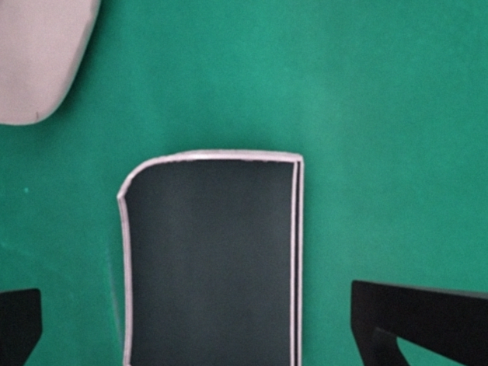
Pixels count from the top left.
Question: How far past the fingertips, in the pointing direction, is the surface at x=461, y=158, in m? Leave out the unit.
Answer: 0.038

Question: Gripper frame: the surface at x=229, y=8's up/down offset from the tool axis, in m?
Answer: 0.112 up

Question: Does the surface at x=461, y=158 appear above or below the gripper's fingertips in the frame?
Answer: above

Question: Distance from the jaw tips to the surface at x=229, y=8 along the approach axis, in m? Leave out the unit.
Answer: 0.072

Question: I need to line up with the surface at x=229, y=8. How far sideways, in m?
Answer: 0.008 right

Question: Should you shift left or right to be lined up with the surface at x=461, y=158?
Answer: right

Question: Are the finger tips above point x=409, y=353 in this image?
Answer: yes

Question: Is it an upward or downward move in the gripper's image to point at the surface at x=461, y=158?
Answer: up

